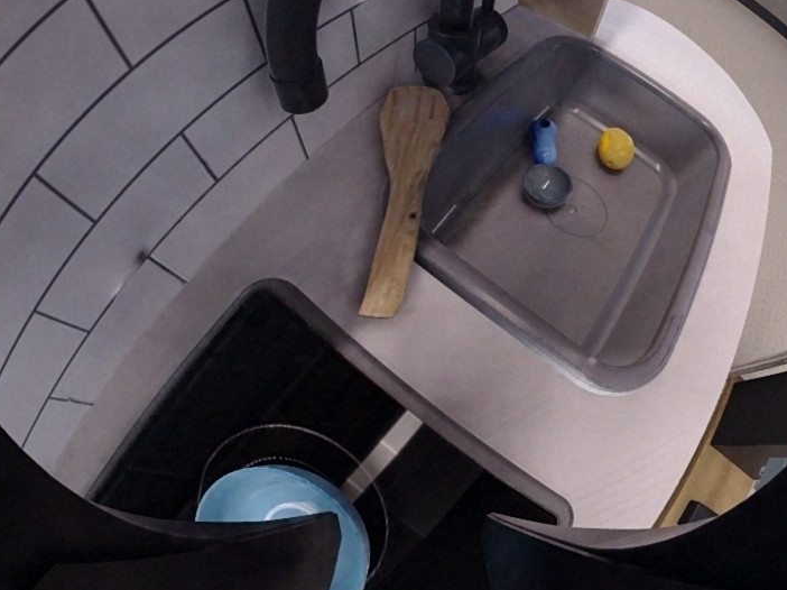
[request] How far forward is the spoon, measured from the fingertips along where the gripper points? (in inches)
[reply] 7.7
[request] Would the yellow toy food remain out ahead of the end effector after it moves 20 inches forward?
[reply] No
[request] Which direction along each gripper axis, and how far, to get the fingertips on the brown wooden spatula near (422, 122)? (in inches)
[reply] right: 0.1 / up: 5.2 / forward: 5.5
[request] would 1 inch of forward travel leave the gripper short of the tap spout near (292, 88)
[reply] Yes
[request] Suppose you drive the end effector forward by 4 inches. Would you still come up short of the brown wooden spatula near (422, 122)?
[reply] Yes
